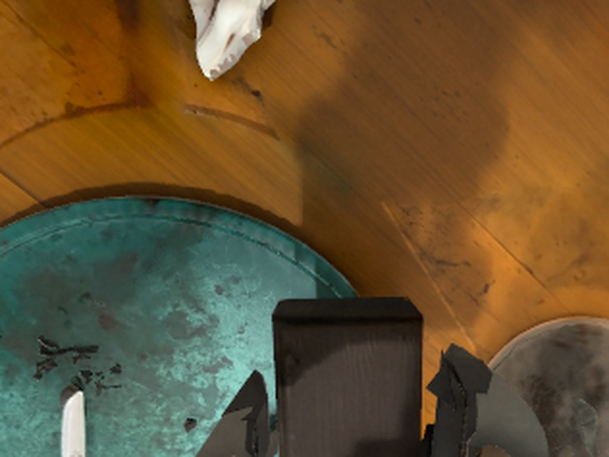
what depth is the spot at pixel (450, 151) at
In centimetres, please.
18.6 centimeters
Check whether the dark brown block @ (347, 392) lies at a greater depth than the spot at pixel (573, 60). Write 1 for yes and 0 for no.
0
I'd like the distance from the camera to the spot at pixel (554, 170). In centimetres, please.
18.4 centimeters
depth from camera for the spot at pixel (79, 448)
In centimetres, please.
22.2 centimeters
